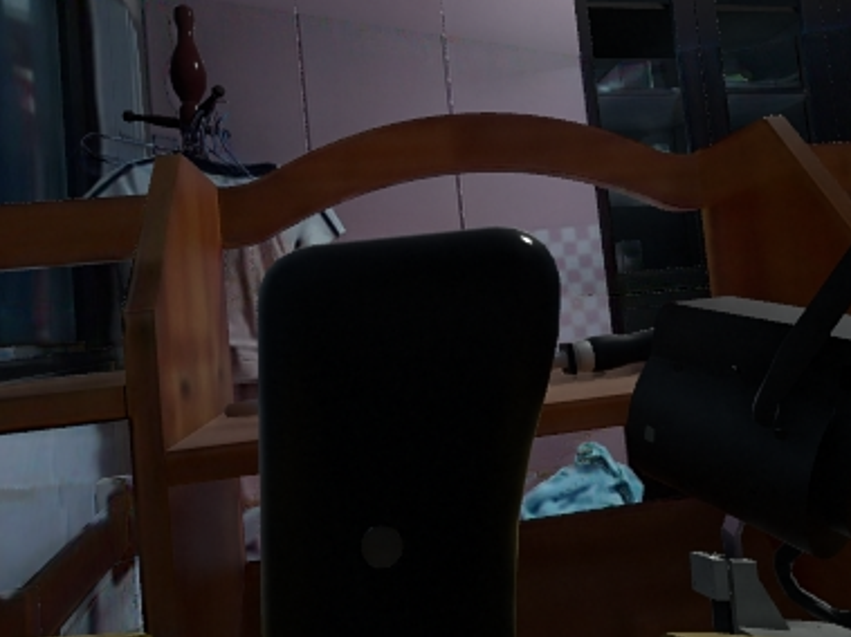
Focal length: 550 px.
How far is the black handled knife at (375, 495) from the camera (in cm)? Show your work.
Physical size ≈ 2.6 cm
Opposite edges: (261, 495), (523, 495)
Apparent size = 523 - 261 = 262 px
Distance = focal length * physical size / apparent size = 550 * 2.6 / 262 = 5.5 cm
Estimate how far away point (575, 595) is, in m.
0.34
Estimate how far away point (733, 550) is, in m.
0.22
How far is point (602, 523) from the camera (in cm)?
36.7
